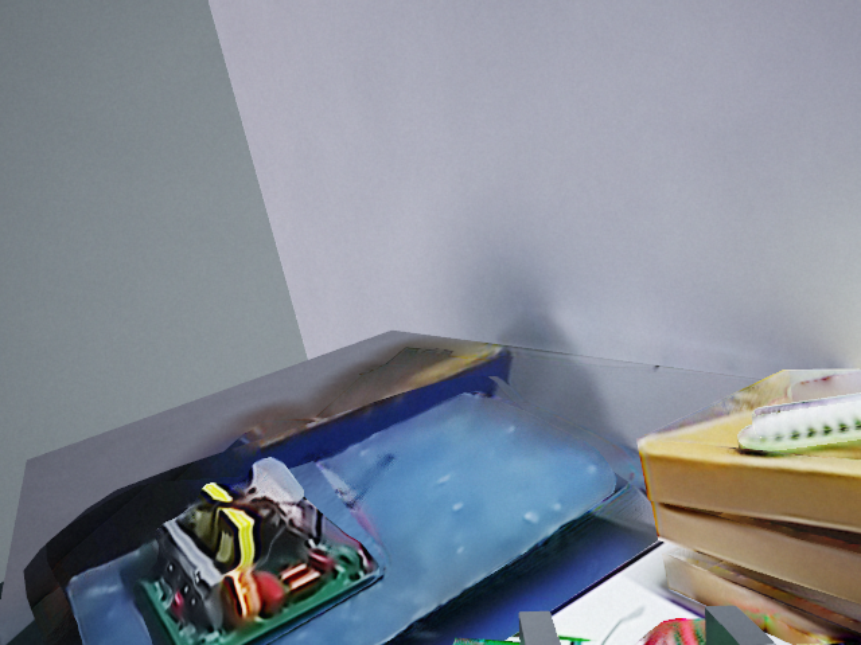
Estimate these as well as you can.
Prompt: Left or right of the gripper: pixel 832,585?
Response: right

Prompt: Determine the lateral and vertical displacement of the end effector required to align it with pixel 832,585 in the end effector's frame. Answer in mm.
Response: right: 164 / down: 71

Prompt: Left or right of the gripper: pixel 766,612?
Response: right

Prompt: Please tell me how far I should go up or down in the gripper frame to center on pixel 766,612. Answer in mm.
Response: down: 94

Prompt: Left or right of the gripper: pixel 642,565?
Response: right

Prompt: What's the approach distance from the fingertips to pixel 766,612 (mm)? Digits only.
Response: 250

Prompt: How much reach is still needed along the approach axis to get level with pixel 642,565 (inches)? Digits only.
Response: 13.9

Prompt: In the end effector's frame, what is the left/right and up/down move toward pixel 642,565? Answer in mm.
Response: right: 98 / down: 104

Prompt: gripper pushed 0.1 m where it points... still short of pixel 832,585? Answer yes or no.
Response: Yes

